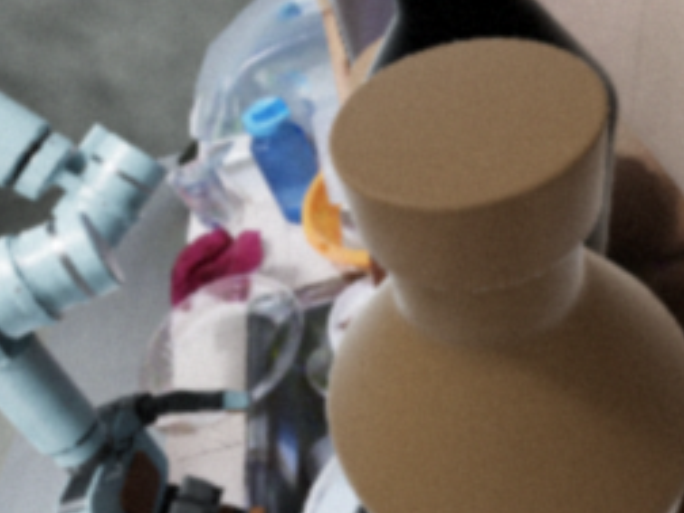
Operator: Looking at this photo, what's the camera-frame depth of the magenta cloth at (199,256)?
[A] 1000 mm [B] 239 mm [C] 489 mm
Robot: A
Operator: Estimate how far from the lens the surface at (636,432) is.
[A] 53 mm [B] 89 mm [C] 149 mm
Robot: B
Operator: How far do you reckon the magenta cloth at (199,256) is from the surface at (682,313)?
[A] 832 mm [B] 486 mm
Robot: A
